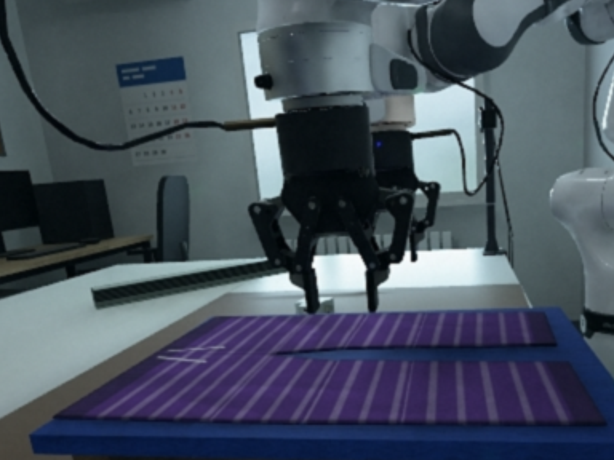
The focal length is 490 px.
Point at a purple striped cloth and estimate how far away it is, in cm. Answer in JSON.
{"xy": [195, 388], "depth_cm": 51.3}
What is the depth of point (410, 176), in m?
0.646
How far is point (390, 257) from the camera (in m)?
0.409
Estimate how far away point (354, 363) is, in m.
0.549
